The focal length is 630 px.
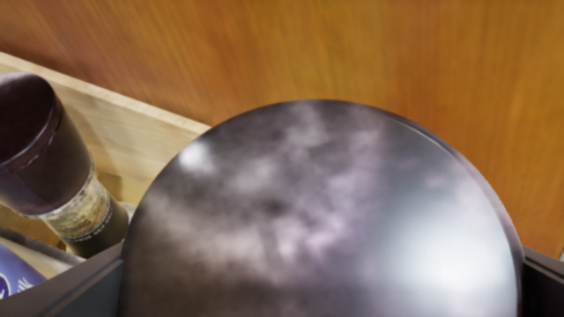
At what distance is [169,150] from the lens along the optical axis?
388 millimetres

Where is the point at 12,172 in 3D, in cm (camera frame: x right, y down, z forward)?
(-12.3, 0.6, 28.8)

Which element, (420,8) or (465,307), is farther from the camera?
(420,8)

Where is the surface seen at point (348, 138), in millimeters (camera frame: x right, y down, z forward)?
(10, -3, 99)

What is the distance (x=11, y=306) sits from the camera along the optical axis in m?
0.067

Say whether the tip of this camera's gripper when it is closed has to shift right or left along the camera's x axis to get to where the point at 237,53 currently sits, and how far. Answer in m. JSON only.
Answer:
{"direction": "left", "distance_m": 0.026}

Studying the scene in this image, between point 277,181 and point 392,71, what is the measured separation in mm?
180

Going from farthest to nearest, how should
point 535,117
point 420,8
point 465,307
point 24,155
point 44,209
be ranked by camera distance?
point 44,209, point 24,155, point 535,117, point 420,8, point 465,307

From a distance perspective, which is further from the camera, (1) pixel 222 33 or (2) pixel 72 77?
(2) pixel 72 77

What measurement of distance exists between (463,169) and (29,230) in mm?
365

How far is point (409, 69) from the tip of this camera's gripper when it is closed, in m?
0.159

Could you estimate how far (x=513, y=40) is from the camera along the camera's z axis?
0.224 metres

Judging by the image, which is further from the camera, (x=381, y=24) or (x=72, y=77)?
(x=72, y=77)

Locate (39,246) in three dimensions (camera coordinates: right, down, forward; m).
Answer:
(-0.124, 0.045, 0.323)

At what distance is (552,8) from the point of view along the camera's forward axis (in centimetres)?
20.7

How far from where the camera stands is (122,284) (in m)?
0.089

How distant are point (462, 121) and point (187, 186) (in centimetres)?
20.3

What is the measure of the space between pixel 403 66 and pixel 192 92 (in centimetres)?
13.0

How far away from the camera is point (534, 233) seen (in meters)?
0.330

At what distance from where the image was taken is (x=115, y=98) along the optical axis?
0.364 meters

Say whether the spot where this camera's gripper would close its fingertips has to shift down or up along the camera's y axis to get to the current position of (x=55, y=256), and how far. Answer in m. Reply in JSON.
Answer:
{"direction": "down", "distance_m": 0.033}

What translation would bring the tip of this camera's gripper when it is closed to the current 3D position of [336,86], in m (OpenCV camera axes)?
(0.020, -0.050, 0.172)

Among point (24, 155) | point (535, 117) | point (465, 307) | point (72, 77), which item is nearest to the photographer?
point (465, 307)

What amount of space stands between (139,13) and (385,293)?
244mm

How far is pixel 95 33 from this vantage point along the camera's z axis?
330 millimetres

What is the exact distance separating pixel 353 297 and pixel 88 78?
12.70 inches

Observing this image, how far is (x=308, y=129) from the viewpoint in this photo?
0.100 meters
